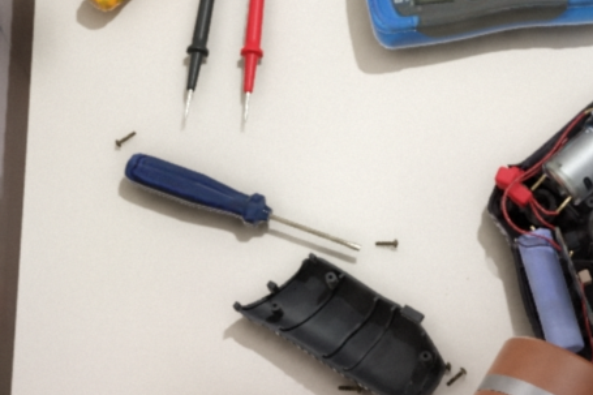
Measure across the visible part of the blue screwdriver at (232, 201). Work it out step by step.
Actual size ≈ 13.5 cm
Edges: (125, 164), (360, 247)
Size in the image = sqrt((360 - 125)^2 + (247 - 164)^2) = 249 px
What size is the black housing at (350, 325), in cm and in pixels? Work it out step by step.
Actual size ≈ 10.5 cm
Edges: (270, 280), (441, 378)
Size in the image = sqrt((441 - 270)^2 + (378 - 280)^2) = 197 px
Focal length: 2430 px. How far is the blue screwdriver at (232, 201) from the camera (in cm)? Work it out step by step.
Distance from the camera = focal length * actual size / size in the image = 2430 * 13.5 / 249 = 131.7 cm
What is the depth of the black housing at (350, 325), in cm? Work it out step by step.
Distance from the camera = focal length * actual size / size in the image = 2430 * 10.5 / 197 = 129.5 cm
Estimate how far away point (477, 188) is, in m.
1.301
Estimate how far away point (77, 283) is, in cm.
129.2
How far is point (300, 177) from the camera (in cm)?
130.8
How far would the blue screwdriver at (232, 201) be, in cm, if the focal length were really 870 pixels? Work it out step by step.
Distance from the camera = focal length * actual size / size in the image = 870 * 13.5 / 249 = 47.2 cm
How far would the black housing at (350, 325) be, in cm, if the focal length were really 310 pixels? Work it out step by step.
Distance from the camera = focal length * actual size / size in the image = 310 * 10.5 / 197 = 16.5 cm
